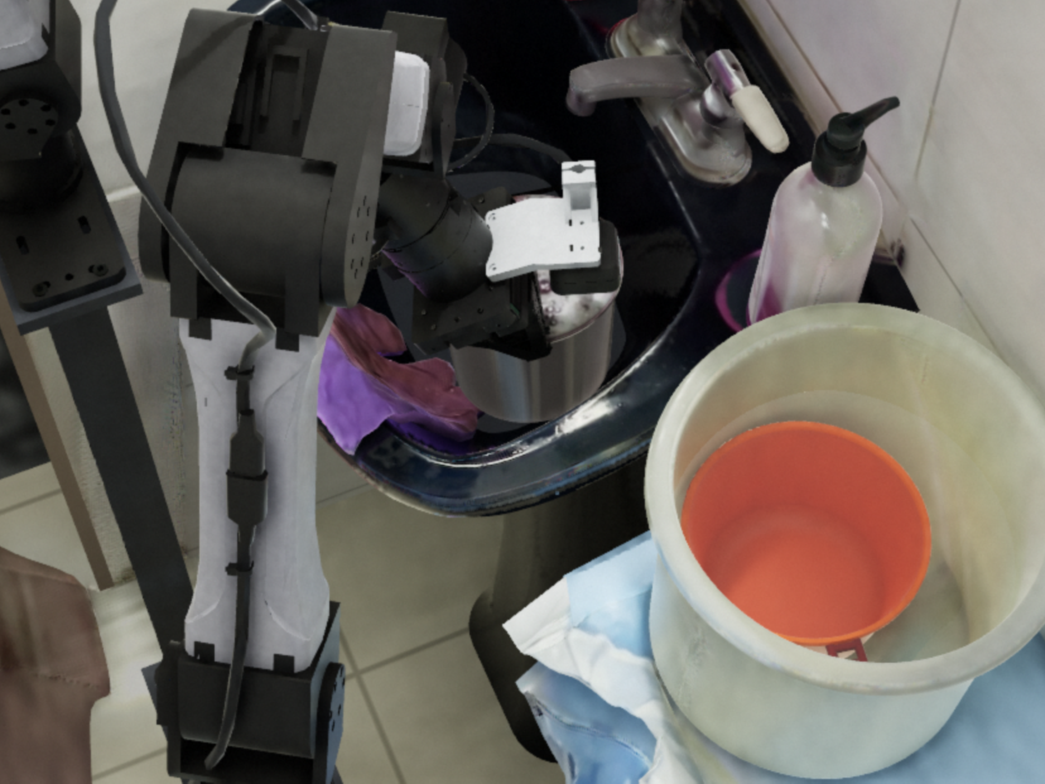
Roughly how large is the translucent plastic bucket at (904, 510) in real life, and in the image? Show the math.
Real span: about 28.0 cm
Opposite edges: (670, 693), (1004, 363)
Span in the image = sqrt((1004 - 670)^2 + (693 - 363)^2) = 470 px
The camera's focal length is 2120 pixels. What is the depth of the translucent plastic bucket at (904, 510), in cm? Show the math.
Distance = focal length * real span / span in the image = 2120 * 28.0 / 470 = 126.3 cm
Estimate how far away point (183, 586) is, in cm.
183.8
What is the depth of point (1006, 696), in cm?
130.7
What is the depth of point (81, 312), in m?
1.330
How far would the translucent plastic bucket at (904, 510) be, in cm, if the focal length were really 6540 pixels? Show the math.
Distance = focal length * real span / span in the image = 6540 * 28.0 / 470 = 389.6 cm
